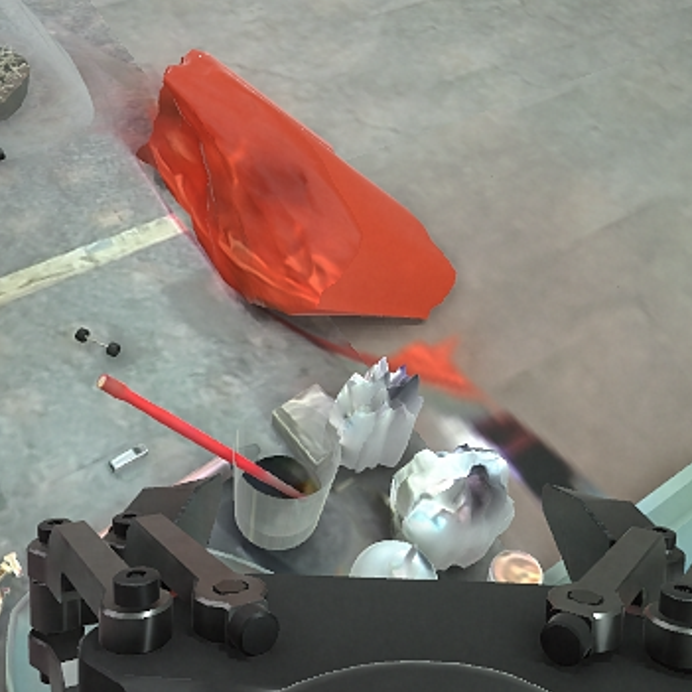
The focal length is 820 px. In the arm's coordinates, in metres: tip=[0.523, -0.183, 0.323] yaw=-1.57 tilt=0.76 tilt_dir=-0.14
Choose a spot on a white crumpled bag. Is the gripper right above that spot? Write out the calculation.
White crumpled bag: at (456, 497)
Where the gripper would land: (302, 683)
Error right in the image ≈ 0.074 m
Error up in the image ≈ 0.088 m
Image right, in the arm's axes = (cos(yaw), sin(yaw)) = (cos(-1.57), sin(-1.57)) = (0.001, -1.000)
Image up, in the arm's axes = (-sin(yaw), cos(yaw)) = (1.000, 0.001)
Move = error right * image right + error up * image up = 0.074 * (0.001, -1.000) + 0.088 * (1.000, 0.001) = (0.088, -0.074) m
Target = tip + move = (0.523, -0.183) + (0.088, -0.074) = (0.611, -0.257) m
Distance to move = sqrt(0.088^2 + (-0.074)^2) = 0.115 m
Lined up (within 0.02 m)? 0.115 >= 0.02, so no
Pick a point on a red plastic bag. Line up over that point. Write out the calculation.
Red plastic bag: at (342, 255)
Where the gripper would land: (302, 683)
Error right in the image ≈ 0.007 m
Error up in the image ≈ 0.259 m
Image right, in the arm's axes = (cos(yaw), sin(yaw)) = (cos(-1.57), sin(-1.57)) = (0.001, -1.000)
Image up, in the arm's axes = (-sin(yaw), cos(yaw)) = (1.000, 0.001)
Move = error right * image right + error up * image up = 0.007 * (0.001, -1.000) + 0.259 * (1.000, 0.001) = (0.259, -0.007) m
Target = tip + move = (0.523, -0.183) + (0.259, -0.007) = (0.782, -0.190) m
Distance to move = sqrt(0.259^2 + (-0.007)^2) = 0.259 m
Lined up before moving (within 0.02 m)? 0.259 >= 0.02, so no
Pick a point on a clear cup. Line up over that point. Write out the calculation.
Clear cup: at (267, 466)
Where the gripper would land: (302, 683)
Error right in the image ≈ -0.028 m
Error up in the image ≈ 0.114 m
Image right, in the arm's axes = (cos(yaw), sin(yaw)) = (cos(-1.57), sin(-1.57)) = (0.001, -1.000)
Image up, in the arm's axes = (-sin(yaw), cos(yaw)) = (1.000, 0.001)
Move = error right * image right + error up * image up = -0.028 * (0.001, -1.000) + 0.114 * (1.000, 0.001) = (0.114, 0.028) m
Target = tip + move = (0.523, -0.183) + (0.114, 0.028) = (0.637, -0.155) m
Distance to move = sqrt(0.114^2 + 0.028^2) = 0.117 m
Lined up before moving (within 0.02 m)? 0.117 >= 0.02, so no
